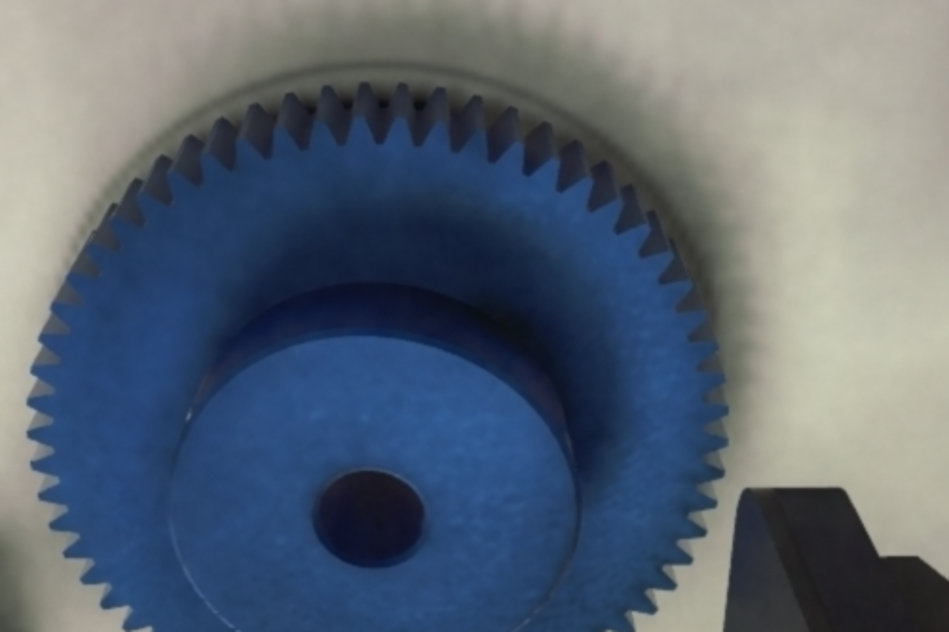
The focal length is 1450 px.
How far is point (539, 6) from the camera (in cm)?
12.1
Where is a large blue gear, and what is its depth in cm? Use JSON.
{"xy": [371, 378], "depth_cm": 11.4}
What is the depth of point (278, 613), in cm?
12.4
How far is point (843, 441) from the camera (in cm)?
14.0
